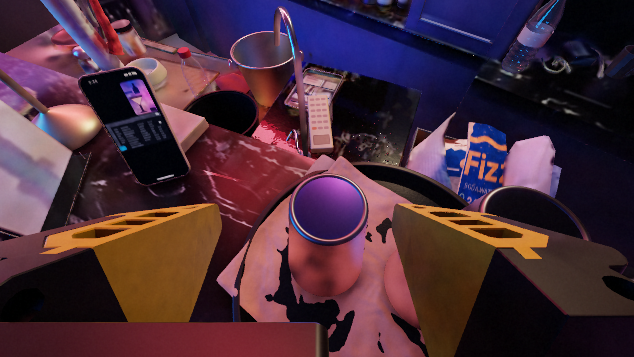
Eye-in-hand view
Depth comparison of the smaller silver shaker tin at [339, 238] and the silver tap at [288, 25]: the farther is the silver tap.
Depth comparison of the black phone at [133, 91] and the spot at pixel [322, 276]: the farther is the black phone at [133, 91].
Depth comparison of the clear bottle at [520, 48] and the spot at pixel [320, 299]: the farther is the clear bottle at [520, 48].
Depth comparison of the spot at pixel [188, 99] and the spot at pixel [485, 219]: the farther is the spot at pixel [188, 99].
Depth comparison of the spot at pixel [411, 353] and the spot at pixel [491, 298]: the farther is the spot at pixel [411, 353].
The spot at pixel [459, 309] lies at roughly 67 mm from the camera.
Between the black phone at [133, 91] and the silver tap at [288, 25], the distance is 209 mm.
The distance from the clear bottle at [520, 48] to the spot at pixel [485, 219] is 1092 mm.
